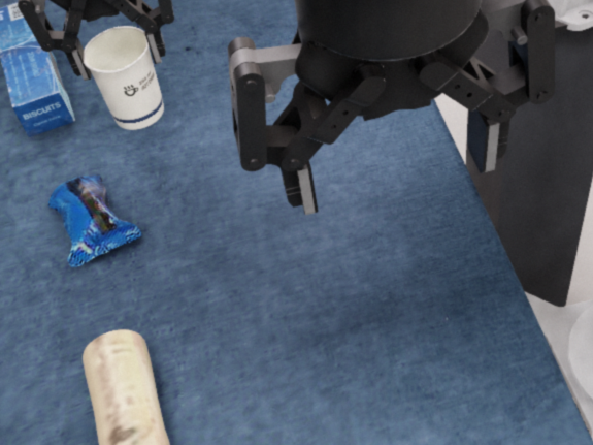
Physically, the white paper cup is about 11 centimetres in length.
The width across the white paper cup works out to 6 centimetres.
Taking depth into account, the white paper cup at (109, 64) and the blue wrapped snack packet at (91, 210) are 15 centimetres apart.
Checking the white paper cup against the cylinder at (119, 375), the farther from the camera turns out to be the white paper cup.
